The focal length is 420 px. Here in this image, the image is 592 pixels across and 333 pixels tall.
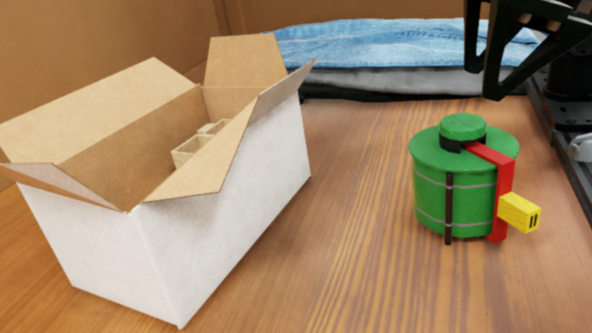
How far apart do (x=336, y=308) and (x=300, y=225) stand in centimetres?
12.2

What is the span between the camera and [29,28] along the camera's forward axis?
0.673 metres

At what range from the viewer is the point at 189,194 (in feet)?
0.946

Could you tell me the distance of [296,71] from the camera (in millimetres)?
386

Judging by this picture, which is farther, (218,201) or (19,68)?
(19,68)

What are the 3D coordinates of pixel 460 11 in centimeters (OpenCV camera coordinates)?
(41.6, -39.2, 106.1)

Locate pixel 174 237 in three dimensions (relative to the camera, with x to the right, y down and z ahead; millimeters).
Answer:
(-93, 55, 330)

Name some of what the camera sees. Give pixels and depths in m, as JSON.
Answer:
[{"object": "hat", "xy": [442, 146], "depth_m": 0.380}, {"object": "black clothing", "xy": [312, 95], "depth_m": 0.777}, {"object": "carton", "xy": [116, 200], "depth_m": 0.451}, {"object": "yellow block", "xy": [523, 219], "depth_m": 0.333}]

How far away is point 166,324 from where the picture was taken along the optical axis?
1.178 ft

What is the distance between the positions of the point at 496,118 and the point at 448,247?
0.971ft

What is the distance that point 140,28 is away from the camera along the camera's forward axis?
3.035ft

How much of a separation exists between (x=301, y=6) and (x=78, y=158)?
0.896 metres

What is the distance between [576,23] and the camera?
0.274m

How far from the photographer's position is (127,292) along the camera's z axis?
0.363m

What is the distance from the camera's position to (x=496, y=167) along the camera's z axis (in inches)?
13.53

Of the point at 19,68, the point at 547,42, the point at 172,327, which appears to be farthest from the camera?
the point at 19,68

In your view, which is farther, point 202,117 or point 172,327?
point 202,117

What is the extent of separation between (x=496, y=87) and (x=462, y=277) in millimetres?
157
